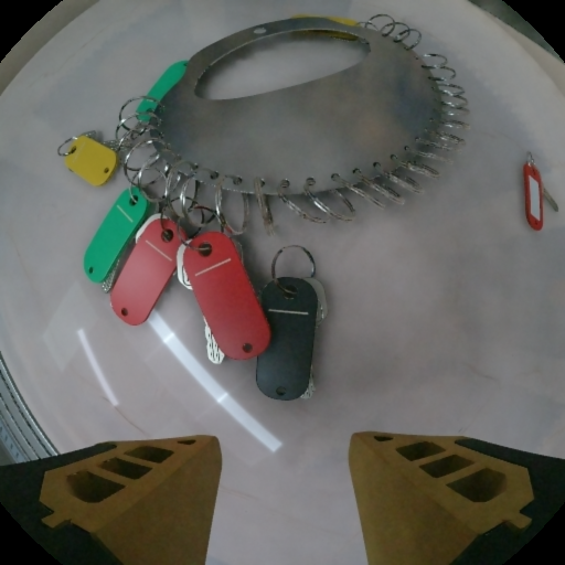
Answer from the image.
Determine the left-right offset of the green key tag located at 105,268 from the fingertips. Measure in cm.
left by 8.3 centimeters
Distance from the end of the fingers to the red key tag located at 139,275, please. Measure in cm.
9.0 centimeters
how much to nudge the hand left or right for the black key tag located at 301,310
Measure in cm.
right by 0.7 centimeters
Should the arm shift up or down, in the image from its camera, to be aimed at the grey keyring located at 212,137?
up
Must the end effector translate rightward to align with the yellow key tag located at 85,146?
no
Along the approach axis only, how far from the fingertips to the green key tag located at 105,268? Measure in cm.
3.0 centimeters
